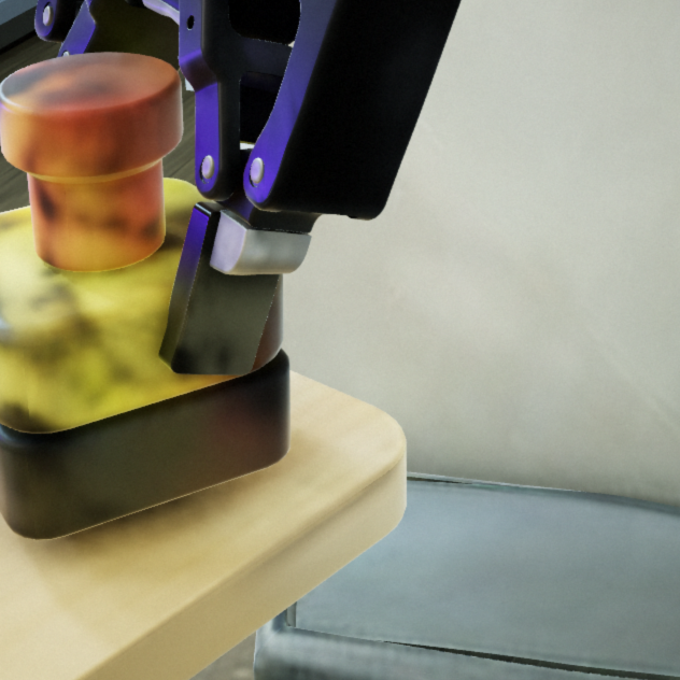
Q: distance between the spot at (451, 378) and the spot at (455, 564)? Give it in centimeters. Write numbers in words. Answer: seventeen centimetres
Which one's nearer, the spot at (57, 215) or the spot at (451, 378)? Answer: the spot at (57, 215)
how far away is the spot at (254, 100) from the camera in this shot
Give it in centimeters. Write numbers in words. Answer: thirty-one centimetres
